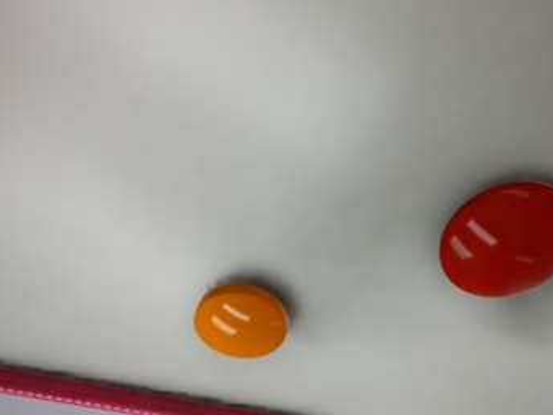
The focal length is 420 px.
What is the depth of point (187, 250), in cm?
12.6
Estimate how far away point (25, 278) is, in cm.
13.3
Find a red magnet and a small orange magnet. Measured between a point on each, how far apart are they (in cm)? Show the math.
Red magnet: at (511, 248), depth ≈ 11.3 cm
Small orange magnet: at (247, 307), depth ≈ 12.7 cm
Difference across the image ≈ 7.6 cm
Depth difference = 12.7 - 11.3 = 1.4 cm
Total distance = sqrt(difference across the image^2 + depth difference^2) = sqrt(7.6^2 + 1.4^2) = 7.7 cm
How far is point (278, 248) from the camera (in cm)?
12.6
